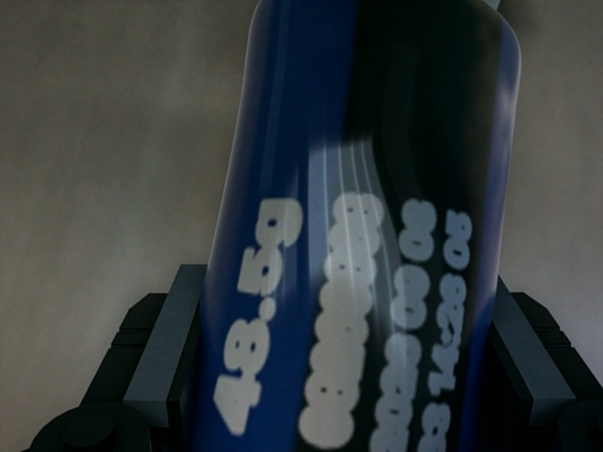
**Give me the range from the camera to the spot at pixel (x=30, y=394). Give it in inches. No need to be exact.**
5 inches

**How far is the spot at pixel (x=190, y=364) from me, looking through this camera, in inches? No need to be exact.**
3 inches

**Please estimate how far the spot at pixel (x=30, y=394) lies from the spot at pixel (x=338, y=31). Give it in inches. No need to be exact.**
4 inches

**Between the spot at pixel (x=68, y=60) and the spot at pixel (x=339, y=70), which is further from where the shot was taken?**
the spot at pixel (x=68, y=60)

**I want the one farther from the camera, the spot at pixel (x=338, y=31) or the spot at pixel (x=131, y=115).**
the spot at pixel (x=131, y=115)

